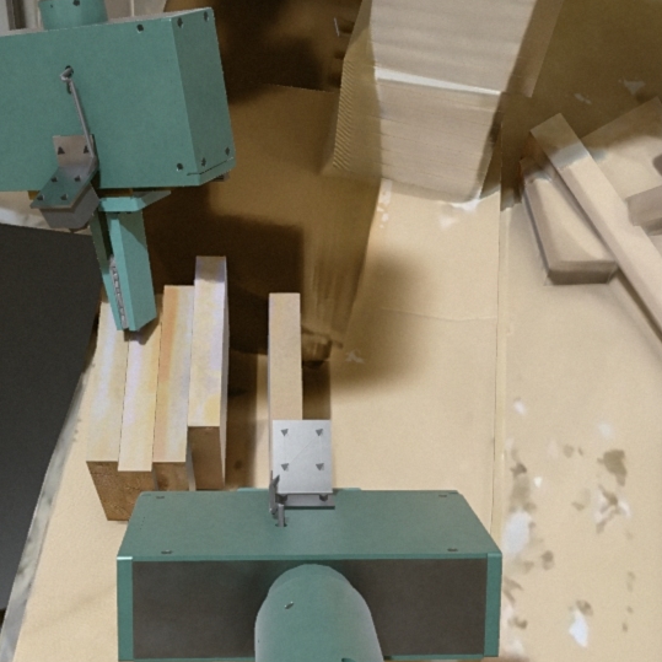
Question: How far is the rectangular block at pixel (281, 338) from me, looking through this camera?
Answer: Looks like 653 mm.

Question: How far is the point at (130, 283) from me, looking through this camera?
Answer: Looks like 617 mm.

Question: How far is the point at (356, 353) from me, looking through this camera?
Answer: Looks like 770 mm.

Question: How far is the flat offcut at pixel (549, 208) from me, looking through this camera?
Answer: Looks like 856 mm.

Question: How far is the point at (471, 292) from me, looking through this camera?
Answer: Looks like 802 mm.

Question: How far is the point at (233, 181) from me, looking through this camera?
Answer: Looks like 840 mm.

